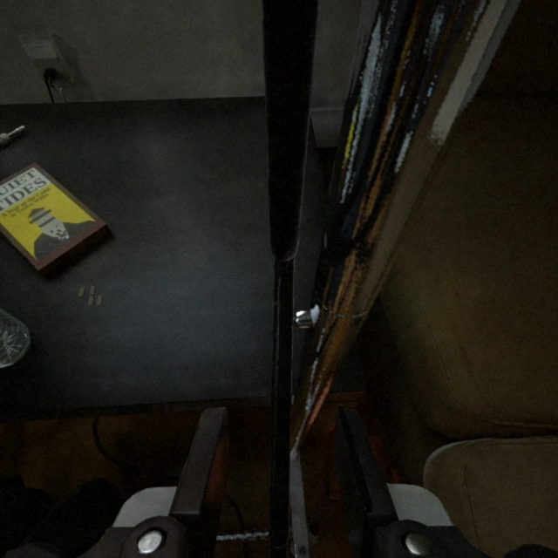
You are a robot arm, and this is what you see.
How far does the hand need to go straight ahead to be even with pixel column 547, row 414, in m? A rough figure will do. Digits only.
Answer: 0.25
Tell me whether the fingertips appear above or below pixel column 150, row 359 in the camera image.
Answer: Below
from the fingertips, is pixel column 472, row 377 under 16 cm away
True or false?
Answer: False
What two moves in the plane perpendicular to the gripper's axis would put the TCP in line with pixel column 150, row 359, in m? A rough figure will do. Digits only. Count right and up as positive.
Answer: -0.15, -0.13
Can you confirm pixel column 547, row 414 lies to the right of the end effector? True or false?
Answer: True
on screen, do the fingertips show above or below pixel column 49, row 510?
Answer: Above
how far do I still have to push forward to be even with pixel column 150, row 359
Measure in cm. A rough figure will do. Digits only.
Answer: 29
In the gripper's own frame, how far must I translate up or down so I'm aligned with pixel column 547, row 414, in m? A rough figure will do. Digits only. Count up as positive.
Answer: -0.17
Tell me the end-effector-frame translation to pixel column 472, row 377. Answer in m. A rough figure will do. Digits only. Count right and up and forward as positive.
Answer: 0.22, -0.14, 0.27
